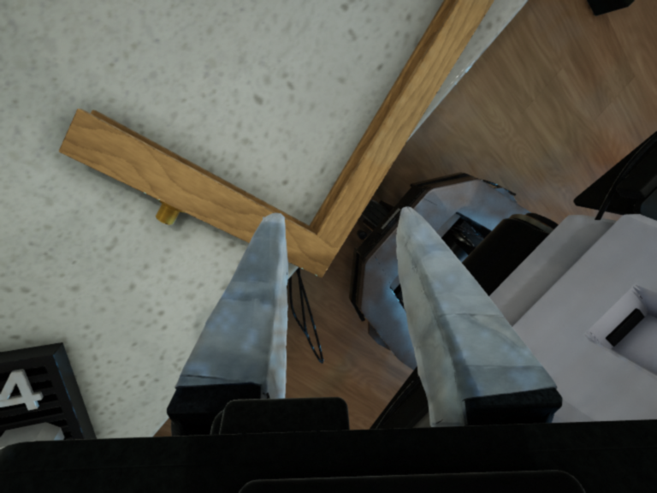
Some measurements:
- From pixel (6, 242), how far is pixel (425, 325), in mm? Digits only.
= 177
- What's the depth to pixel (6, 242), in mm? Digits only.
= 149
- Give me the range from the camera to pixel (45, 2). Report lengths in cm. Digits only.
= 12.7
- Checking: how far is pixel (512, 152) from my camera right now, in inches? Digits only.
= 45.1
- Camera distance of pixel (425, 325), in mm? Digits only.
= 78
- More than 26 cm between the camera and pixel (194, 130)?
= No.
